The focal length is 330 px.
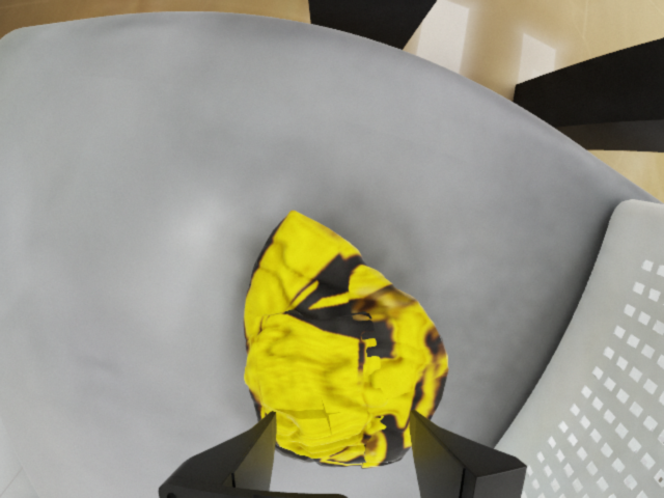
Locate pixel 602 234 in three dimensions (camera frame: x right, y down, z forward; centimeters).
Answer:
(24.5, -1.3, 23.1)

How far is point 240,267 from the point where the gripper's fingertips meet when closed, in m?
0.13

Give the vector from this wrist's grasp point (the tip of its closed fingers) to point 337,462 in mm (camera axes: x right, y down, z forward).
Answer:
(-2, 51, 32)

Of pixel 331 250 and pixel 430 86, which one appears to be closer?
pixel 331 250

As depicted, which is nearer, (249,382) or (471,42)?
(249,382)

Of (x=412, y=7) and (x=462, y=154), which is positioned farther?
(x=412, y=7)

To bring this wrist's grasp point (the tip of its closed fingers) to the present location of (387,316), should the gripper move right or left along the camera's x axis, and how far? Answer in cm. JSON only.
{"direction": "right", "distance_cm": 2.3}

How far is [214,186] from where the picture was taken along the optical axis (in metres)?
0.22

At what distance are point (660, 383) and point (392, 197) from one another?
0.23 meters

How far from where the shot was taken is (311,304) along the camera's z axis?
0.534ft

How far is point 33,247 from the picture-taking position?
0.735 ft

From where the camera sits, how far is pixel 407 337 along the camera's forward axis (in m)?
0.17

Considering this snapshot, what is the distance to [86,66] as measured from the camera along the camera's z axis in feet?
0.62

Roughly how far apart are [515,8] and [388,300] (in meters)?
0.96

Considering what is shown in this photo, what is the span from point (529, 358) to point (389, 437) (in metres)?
0.17

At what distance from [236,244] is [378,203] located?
0.337 feet

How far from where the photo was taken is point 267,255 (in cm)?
17.5

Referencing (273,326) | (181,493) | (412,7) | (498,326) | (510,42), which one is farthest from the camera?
(510,42)

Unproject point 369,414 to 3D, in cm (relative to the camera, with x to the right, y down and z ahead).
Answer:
(2.1, 9.1, 16.7)

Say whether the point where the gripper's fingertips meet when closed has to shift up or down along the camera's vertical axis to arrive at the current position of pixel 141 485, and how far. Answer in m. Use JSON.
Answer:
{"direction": "down", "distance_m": 0.213}

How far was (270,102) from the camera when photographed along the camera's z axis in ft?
0.67

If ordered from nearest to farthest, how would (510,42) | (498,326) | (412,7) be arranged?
(498,326), (412,7), (510,42)

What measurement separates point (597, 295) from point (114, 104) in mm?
417

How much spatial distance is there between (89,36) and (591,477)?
515 millimetres

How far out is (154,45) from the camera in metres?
0.19

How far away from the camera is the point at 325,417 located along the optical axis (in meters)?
0.16

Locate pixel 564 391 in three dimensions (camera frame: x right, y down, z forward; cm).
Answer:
(19.8, 12.1, 21.6)
